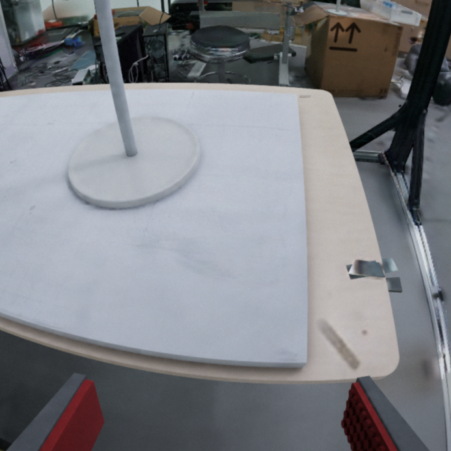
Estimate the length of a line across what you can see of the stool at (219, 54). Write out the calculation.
True size ≈ 25.9 cm
Edge pixels: (192, 54), (246, 54)
Size in the image = 246 − 192 = 54 px
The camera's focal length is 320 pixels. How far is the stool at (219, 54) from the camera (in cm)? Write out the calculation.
Distance from the camera = focal length × true size ÷ size in the image = 320 × 25.9 ÷ 54 = 153.5 cm
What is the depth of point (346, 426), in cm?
8.2
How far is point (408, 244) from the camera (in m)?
1.093
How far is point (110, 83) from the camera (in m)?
0.386
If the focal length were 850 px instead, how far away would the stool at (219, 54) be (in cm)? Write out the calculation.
Distance from the camera = focal length × true size ÷ size in the image = 850 × 25.9 ÷ 54 = 407.7 cm
